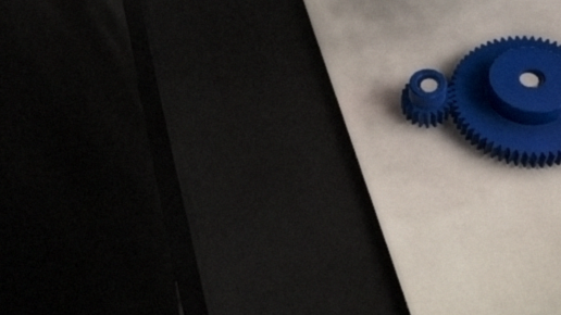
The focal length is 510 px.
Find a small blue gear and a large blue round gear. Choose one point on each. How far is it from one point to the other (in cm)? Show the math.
Small blue gear: at (431, 104), depth ≈ 22.0 cm
Large blue round gear: at (483, 85), depth ≈ 22.5 cm
Gap in the image plane ≈ 2.6 cm
Depth gap = 22.5 - 22.0 = 0.5 cm
Total distance = sqrt(gap in the image plane^2 + depth gap^2) = sqrt(2.6^2 + 0.5^2) = 2.6 cm
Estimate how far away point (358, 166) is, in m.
0.234
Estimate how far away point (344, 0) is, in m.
0.285
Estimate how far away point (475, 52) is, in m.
0.235
